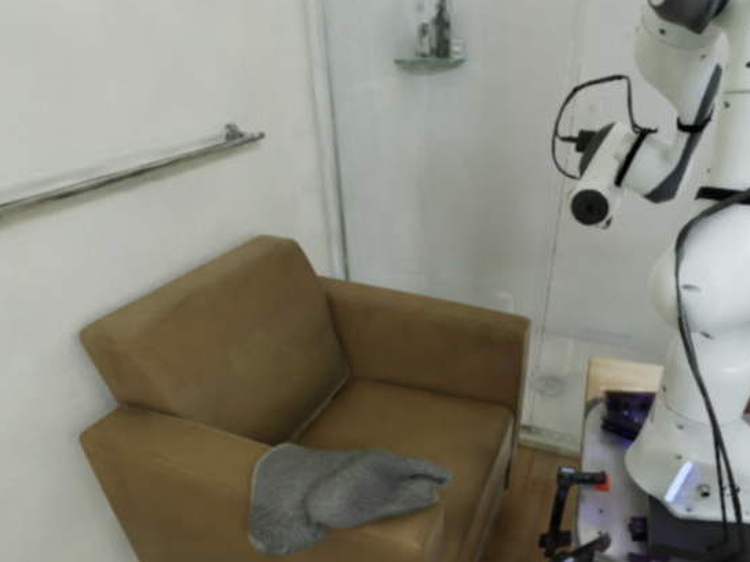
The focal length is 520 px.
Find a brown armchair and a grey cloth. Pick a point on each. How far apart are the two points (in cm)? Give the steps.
Brown armchair: pixel (338, 366), depth ≈ 150.5 cm
Grey cloth: pixel (374, 481), depth ≈ 81.1 cm
Difference in the image plane ≈ 25.2 cm
Depth difference = 150.5 − 81.1 = 69.4 cm
Distance = √(difference in the image plane² + depth difference²) = √(25.2² + 69.4²) = 73.8 cm
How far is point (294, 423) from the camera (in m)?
1.330
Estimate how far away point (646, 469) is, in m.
0.752
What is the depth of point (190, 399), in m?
1.039
